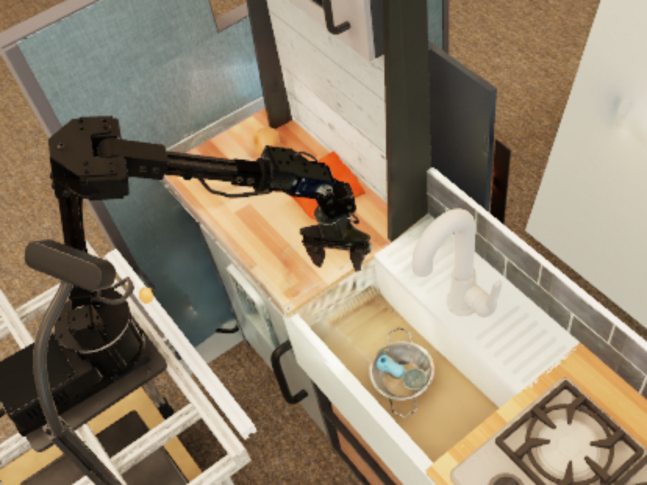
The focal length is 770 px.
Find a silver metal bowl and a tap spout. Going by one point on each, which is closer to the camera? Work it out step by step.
Silver metal bowl: at (396, 352), depth ≈ 119.5 cm
Tap spout: at (438, 232), depth ≈ 93.6 cm
Comparison: 93.6 < 119.5
Answer: tap spout
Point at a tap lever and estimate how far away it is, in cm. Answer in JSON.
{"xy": [480, 305], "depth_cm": 106.7}
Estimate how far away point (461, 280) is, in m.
1.07
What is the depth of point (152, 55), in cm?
120.8
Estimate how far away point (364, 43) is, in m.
0.93
